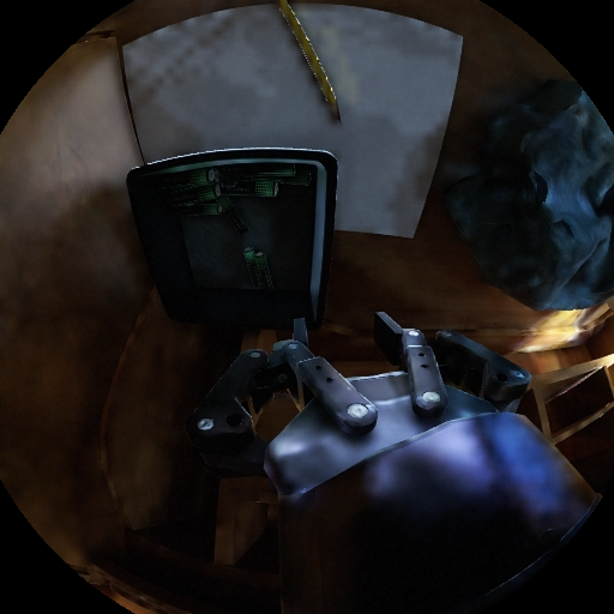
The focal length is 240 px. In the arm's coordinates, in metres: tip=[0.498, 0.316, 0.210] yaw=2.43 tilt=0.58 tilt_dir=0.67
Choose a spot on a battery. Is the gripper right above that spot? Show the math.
Battery: at (233, 218)
Where the gripper would land: (333, 231)
Error right in the picture ≈ -0.096 m
Error up in the picture ≈ 0.030 m
Picture right, in the arm's axes = (cos(yaw), sin(yaw)) = (cos(2.43), sin(2.43)) = (-0.757, 0.653)
Picture up, in the arm's axes = (-sin(yaw), cos(yaw)) = (-0.653, -0.757)
Move = error right · picture right + error up · picture up = -0.096 · (-0.757, 0.653) + 0.030 · (-0.653, -0.757) = (0.053, -0.085) m
Target = tip + move = (0.498, 0.316) + (0.053, -0.085) = (0.551, 0.231) m
Distance to move = √(0.053² + (-0.085)²) = 0.100 m
Lined up (within 0.02 m)? 0.100 ≥ 0.02, so no
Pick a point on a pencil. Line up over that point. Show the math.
Pencil: at (327, 95)
Where the gripper would land: (333, 231)
Error right in the picture ≈ -0.010 m
Error up in the picture ≈ 0.135 m
Picture right, in the arm's axes = (cos(yaw), sin(yaw)) = (cos(2.43), sin(2.43)) = (-0.757, 0.653)
Picture up, in the arm's axes = (-sin(yaw), cos(yaw)) = (-0.653, -0.757)
Move = error right · picture right + error up · picture up = -0.010 · (-0.757, 0.653) + 0.135 · (-0.653, -0.757) = (-0.081, -0.109) m
Target = tip + move = (0.498, 0.316) + (-0.081, -0.109) = (0.417, 0.207) m
Distance to move = √((-0.081)² + (-0.109)²) = 0.136 m
Lined up already (within 0.02 m)? 0.136 ≥ 0.02, so no
